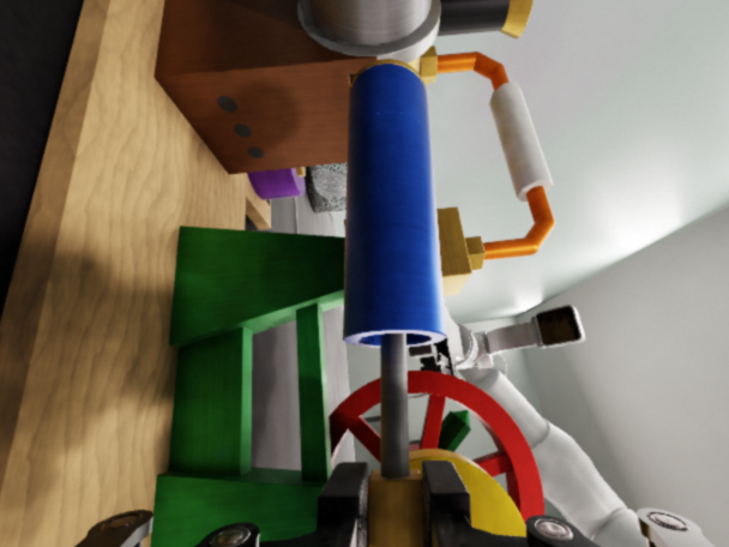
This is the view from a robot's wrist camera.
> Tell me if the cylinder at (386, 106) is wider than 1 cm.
Yes
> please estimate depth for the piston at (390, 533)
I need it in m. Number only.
0.062
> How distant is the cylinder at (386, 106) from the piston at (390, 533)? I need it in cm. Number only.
10.9
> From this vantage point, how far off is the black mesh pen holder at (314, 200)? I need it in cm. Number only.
43.9
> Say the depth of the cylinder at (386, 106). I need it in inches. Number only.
3.3
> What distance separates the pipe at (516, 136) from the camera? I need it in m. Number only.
0.139
